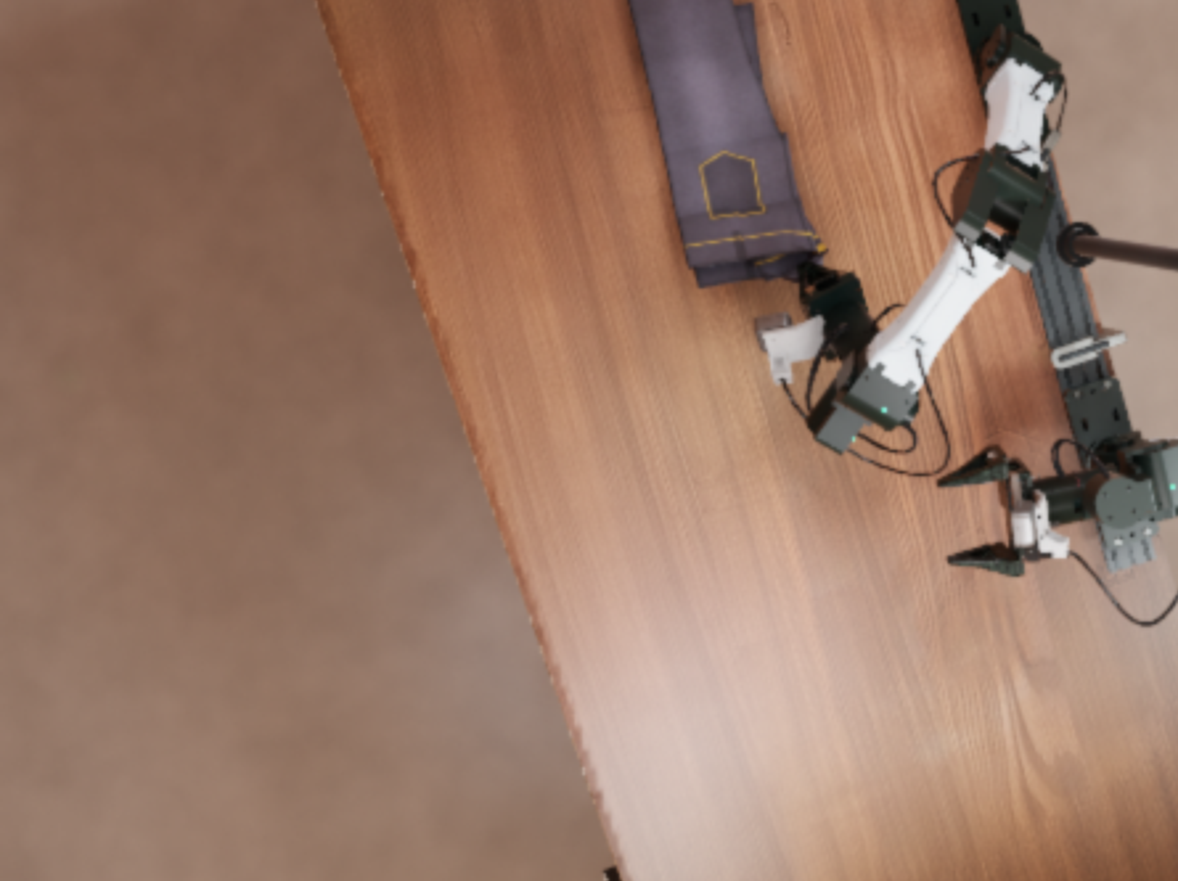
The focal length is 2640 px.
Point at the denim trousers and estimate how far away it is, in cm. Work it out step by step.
Pixel: (686, 59)
Edge pixels: (651, 96), (761, 70)
Apparent size = √((761 - 651)² + (96 - 70)²) = 113 px
Actual size ≈ 13.1 cm
Distance = focal length × actual size / apparent size = 2640 × 13.1 / 113 = 306.1 cm
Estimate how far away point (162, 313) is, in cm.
363.9
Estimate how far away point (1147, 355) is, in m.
3.971
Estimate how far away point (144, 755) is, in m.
3.687
